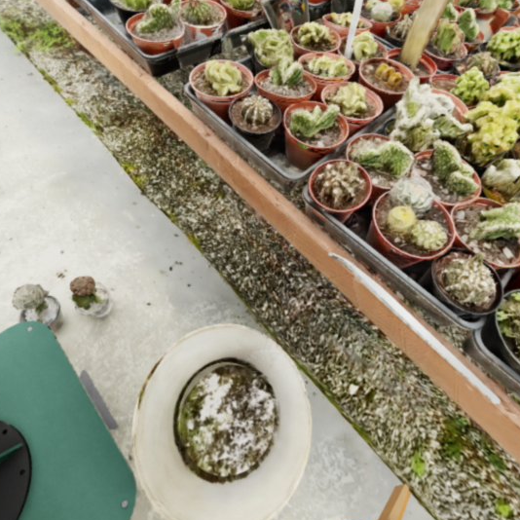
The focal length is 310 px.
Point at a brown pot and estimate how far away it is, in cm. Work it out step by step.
Pixel: (316, 138)
Opposite edges: (285, 137), (348, 130)
Size in the image = sqrt((348 - 285)^2 + (137 - 130)^2) = 63 px
True size ≈ 9.6 cm
Depth = focal length * true size / size in the image = 310 * 9.6 / 63 = 47.2 cm
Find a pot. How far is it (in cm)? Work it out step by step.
Pixel: (164, 31)
Opposite edges: (133, 40), (180, 19)
Size in the image = sqrt((180 - 133)^2 + (40 - 19)^2) = 51 px
True size ≈ 9.7 cm
Depth = focal length * true size / size in the image = 310 * 9.7 / 51 = 59.0 cm
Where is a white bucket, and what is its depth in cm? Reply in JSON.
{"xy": [196, 418], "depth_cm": 87.5}
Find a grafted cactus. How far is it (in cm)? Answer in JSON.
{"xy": [284, 0], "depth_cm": 60.0}
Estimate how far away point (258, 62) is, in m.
0.553
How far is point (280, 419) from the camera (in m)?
0.892
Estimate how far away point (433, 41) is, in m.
0.639
